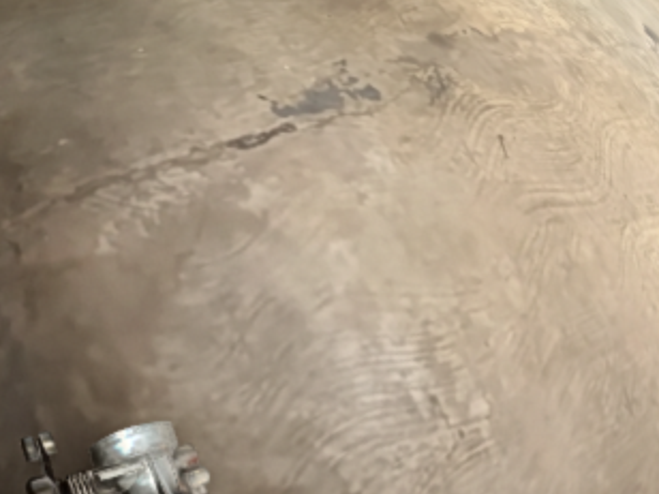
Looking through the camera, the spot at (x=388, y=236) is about 34.0 centimetres away.
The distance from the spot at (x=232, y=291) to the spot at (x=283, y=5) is 27.9 centimetres.
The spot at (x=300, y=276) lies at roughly 30.3 centimetres from the camera.
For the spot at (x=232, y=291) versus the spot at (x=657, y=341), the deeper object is the spot at (x=657, y=341).
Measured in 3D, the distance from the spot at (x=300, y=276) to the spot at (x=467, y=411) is 12.9 centimetres.
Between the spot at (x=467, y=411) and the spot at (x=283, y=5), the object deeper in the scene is the spot at (x=283, y=5).
